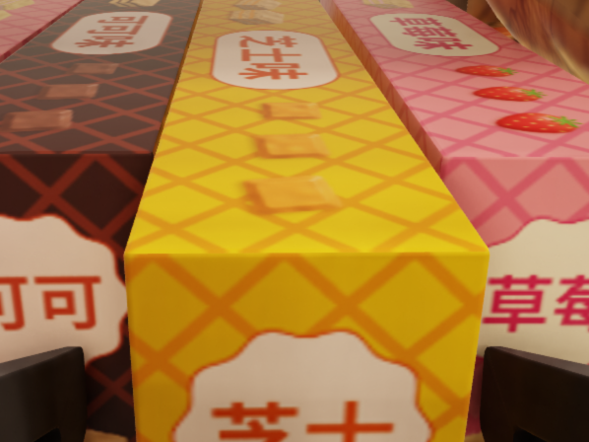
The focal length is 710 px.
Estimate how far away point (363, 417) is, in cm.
8.4
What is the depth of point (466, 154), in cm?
10.3
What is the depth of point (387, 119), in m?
0.12
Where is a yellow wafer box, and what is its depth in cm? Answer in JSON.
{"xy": [259, 187], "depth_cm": 9.1}
